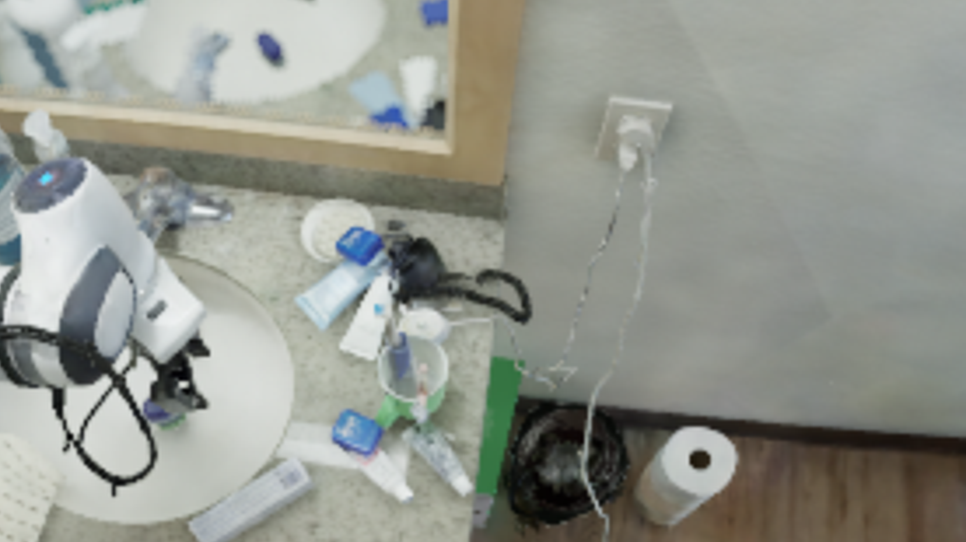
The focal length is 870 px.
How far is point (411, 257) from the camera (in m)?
1.02
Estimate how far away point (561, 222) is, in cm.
113.1
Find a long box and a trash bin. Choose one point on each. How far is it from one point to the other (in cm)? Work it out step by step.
Long box: pixel (274, 484), depth ~ 89.2 cm
Trash bin: pixel (533, 501), depth ~ 157.5 cm
Offset across the image ~ 32.6 cm
Depth offset = 157.5 - 89.2 = 68.3 cm
Total distance = sqrt(offset across the image**2 + depth offset**2) = sqrt(32.6**2 + 68.3**2) = 75.7 cm
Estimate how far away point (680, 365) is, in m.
1.56
